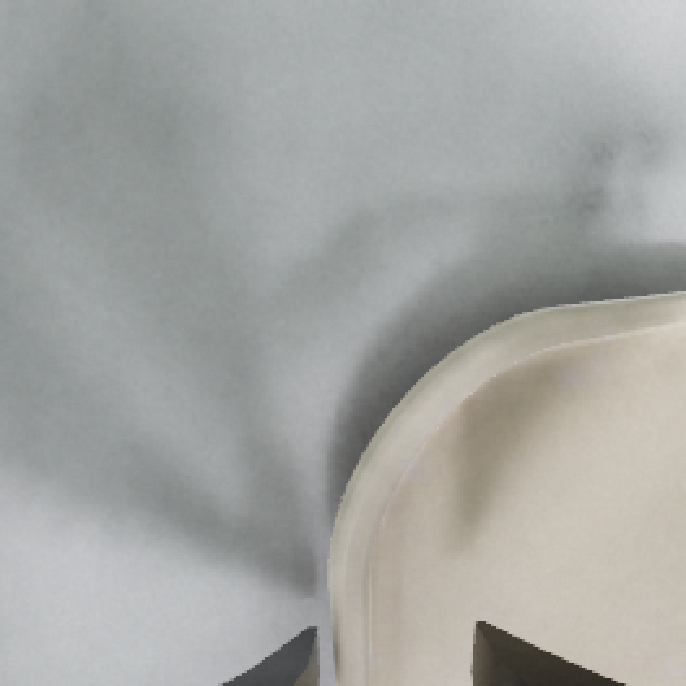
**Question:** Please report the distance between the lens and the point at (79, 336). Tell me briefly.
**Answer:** Looks like 6.7 cm.

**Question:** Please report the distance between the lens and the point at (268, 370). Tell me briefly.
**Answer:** Looks like 7.6 cm.

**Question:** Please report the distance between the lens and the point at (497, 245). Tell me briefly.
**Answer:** Looks like 8.4 cm.

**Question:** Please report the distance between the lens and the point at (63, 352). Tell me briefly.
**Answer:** Looks like 6.6 cm.

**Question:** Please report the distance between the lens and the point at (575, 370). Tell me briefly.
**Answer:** Looks like 9.0 cm.

